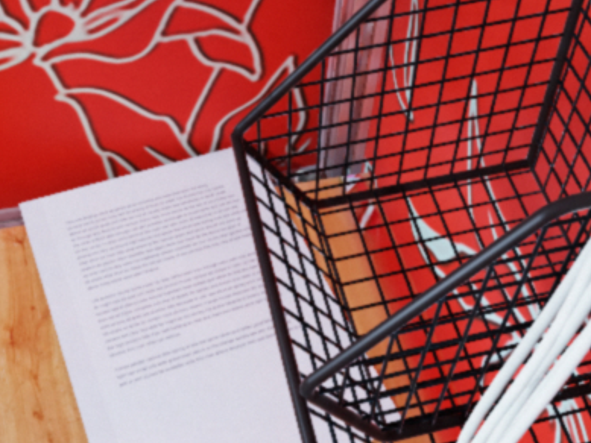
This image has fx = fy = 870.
Is the gap between the camera and the spot at pixel 35,147 smaller than 36 cm?
A: No B: Yes
A: No
Is the gap between the camera and the spot at pixel 123,65 smaller than 130 cm?
A: No B: Yes
B: Yes
Is the gap between the camera and the spot at pixel 31,173 smaller than 50 cm?
A: Yes B: No
B: No
Is the gap between the camera and the spot at pixel 262,298 smaller than 100 cm?
A: No B: Yes
B: Yes
Is the gap between the camera and the spot at pixel 12,410 smaller than 26 cm?
A: Yes B: No
B: No
